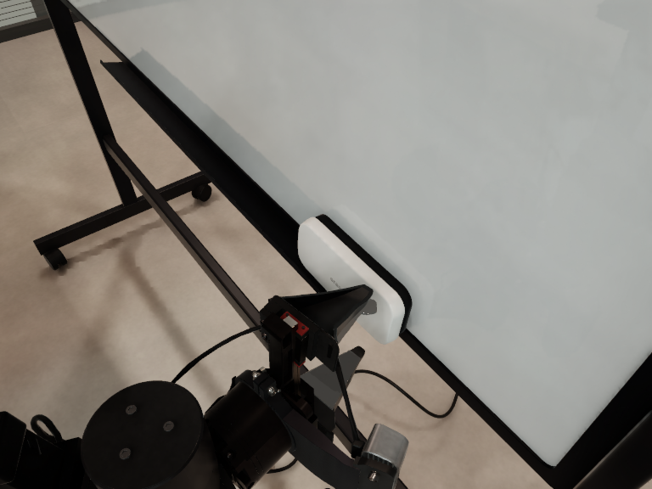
**Is the white block seen at 323,257 more in the foreground than the spot at 52,337?**
Yes

**Check whether the spot at 107,41 lies at a greater depth than the spot at 488,208.**
Yes

**Let me know the depth of the spot at 594,289.**
Around 262mm

**Give the depth of the spot at 426,214 relative to the camera.**
Around 349mm

**The spot at 100,463 is how far from the camera?**
Around 254mm

**Let me know the depth of the spot at 491,435.**
Around 1069mm

**Estimate how far the white block seen at 323,257 lies from the spot at 491,435 in the physical scene.**
Around 804mm

